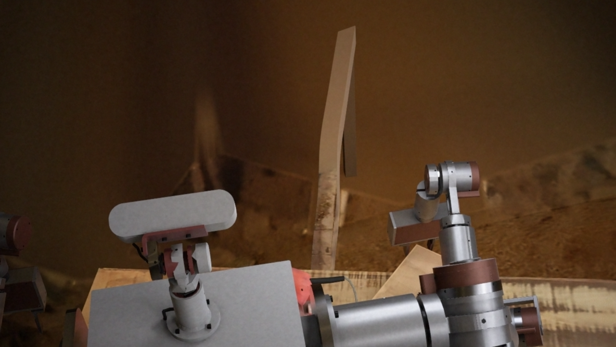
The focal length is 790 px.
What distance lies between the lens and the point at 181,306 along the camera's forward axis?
39.84 inches

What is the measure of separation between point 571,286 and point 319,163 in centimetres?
75.1

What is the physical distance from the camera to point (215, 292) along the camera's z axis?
109.9 centimetres

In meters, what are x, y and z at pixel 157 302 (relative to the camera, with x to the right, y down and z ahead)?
(-0.207, 0.178, 1.092)

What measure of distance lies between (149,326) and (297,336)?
200mm

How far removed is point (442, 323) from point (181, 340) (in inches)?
14.17

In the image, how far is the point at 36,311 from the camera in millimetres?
1659

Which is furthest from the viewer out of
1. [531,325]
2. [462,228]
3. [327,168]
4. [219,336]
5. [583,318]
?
[327,168]

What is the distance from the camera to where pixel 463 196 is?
163.1 centimetres

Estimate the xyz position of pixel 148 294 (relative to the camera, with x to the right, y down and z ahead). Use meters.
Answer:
(-0.221, 0.168, 1.103)

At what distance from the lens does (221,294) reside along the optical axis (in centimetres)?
109.6

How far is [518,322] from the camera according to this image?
1.475 metres

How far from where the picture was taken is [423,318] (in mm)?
1118

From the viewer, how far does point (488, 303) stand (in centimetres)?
111.9

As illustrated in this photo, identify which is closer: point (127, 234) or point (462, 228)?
point (127, 234)

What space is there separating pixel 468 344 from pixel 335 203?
99.9cm

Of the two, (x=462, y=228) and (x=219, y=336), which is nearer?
(x=219, y=336)

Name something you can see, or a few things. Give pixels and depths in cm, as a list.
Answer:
- long wooden beam (337, 120): 235.6 cm
